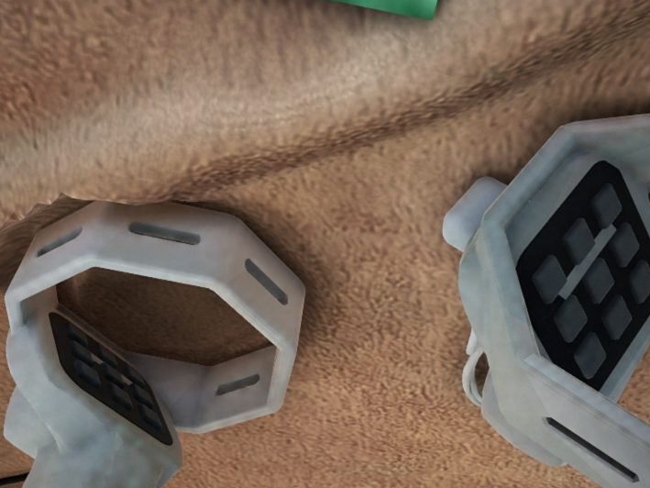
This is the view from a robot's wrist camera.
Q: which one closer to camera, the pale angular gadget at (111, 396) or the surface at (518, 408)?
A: The surface at (518, 408)
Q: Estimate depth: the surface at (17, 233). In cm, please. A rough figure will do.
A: 24 centimeters
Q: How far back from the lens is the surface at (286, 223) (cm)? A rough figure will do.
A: 23 centimeters
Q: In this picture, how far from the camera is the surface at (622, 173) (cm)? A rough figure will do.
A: 20 centimeters
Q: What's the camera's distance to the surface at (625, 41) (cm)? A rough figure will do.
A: 18 centimeters
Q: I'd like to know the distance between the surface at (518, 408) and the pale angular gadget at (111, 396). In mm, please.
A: 134 millimeters
